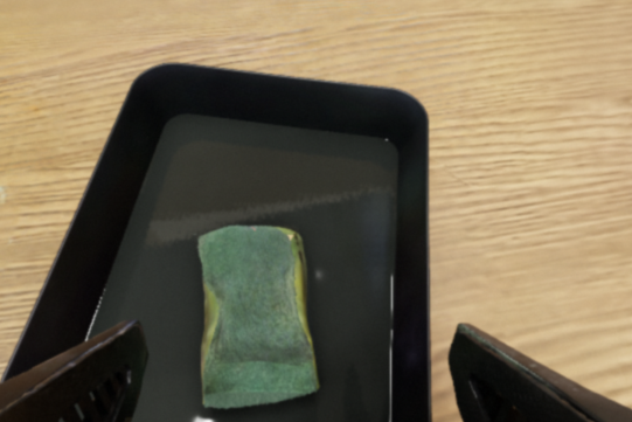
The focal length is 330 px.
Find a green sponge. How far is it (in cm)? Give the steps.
Position in the image: (241, 262)
Edge pixels: (244, 225), (262, 404)
Apparent size = sqrt((262 - 244)^2 + (404 - 225)^2) = 180 px
Real size: about 9.0 cm
Depth = focal length * real size / apparent size = 330 * 9.0 / 180 = 16.5 cm
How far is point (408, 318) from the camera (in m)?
0.173
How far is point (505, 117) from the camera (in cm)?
26.2
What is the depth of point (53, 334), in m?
0.162
